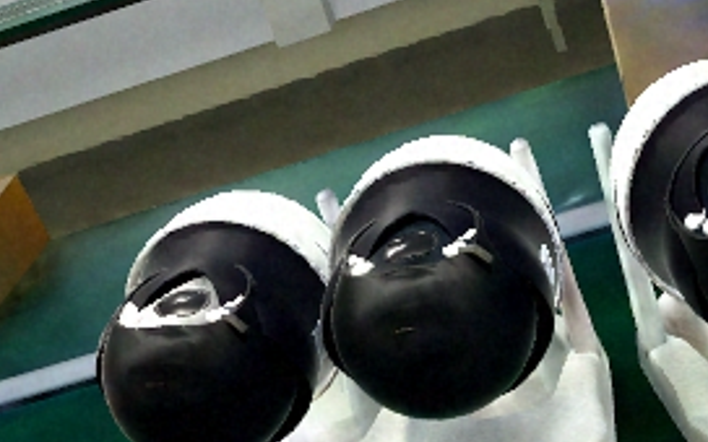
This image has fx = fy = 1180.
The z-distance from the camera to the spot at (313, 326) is 50.6 centimeters.
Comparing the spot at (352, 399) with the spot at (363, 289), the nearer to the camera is the spot at (363, 289).
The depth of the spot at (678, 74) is 48.3 centimeters.
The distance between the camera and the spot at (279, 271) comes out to 50.9 centimeters.
